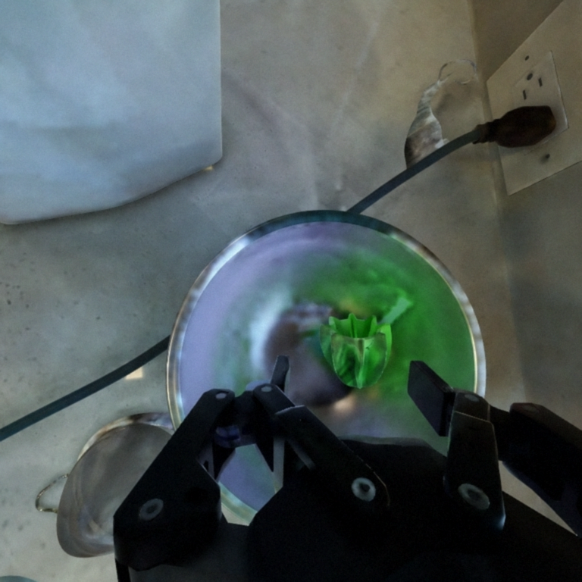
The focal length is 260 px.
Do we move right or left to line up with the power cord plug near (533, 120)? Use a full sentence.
The power cord plug near (533, 120) is positioned to the gripper's right.
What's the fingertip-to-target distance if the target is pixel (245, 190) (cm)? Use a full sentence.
Pixel (245, 190) is located 17.6 centimeters from the end effector's fingertips.
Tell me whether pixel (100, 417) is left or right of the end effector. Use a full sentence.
With respect to the fingers, pixel (100, 417) is located on the left.
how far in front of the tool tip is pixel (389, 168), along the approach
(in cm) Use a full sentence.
The forward distance from the fingertips along the gripper's pointing direction to pixel (389, 168) is 12.3 centimeters.
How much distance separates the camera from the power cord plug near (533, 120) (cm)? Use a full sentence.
The depth of the power cord plug near (533, 120) is 20.3 centimeters.
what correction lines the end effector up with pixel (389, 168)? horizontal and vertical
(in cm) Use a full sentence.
To aim the arm at pixel (389, 168), jog it 5.9 centimeters to the right and 15.2 centimeters up.
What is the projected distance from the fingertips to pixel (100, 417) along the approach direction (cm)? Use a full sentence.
The along-axis distance from the fingertips to pixel (100, 417) works out to 2.6 centimeters.
